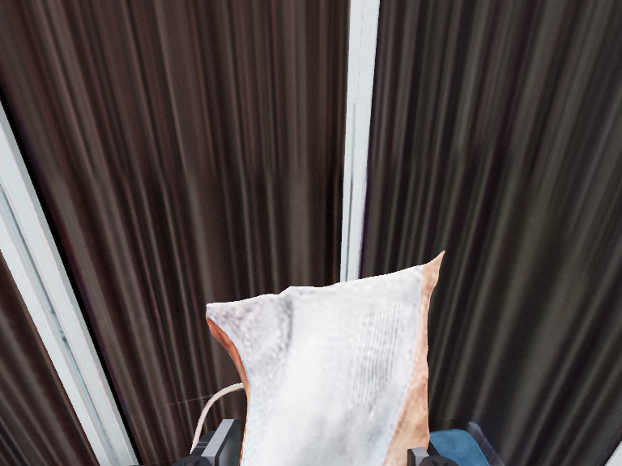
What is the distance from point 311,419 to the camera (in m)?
0.13

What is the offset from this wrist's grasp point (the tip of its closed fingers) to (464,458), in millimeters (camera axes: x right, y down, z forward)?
(221, 232, 372)

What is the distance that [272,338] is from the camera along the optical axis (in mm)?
141

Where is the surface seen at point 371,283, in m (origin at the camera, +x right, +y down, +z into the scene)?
(0.021, 0.018, 0.131)

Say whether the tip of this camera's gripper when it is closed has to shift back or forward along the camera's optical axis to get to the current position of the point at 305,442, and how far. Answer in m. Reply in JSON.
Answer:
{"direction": "back", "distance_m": 0.039}

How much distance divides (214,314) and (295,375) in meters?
0.04

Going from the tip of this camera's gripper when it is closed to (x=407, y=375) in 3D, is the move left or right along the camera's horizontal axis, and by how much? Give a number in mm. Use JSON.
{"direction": "right", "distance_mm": 34}

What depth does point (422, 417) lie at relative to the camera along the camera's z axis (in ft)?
0.46

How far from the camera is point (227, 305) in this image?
146mm

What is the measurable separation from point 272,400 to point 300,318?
0.03m

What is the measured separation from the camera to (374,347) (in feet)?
0.42

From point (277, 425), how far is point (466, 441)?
1.809 ft

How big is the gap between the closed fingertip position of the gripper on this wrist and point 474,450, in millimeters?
505

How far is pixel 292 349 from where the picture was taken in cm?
13.6

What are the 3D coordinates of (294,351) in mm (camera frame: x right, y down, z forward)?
(-6, 43, 136)

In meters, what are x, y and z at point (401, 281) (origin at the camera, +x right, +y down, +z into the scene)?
(0.031, 0.017, 0.130)

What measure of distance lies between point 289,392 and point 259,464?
3.1cm

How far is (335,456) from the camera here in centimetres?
13.2

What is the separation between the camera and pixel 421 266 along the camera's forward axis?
13.1 centimetres

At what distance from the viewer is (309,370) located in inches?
5.16
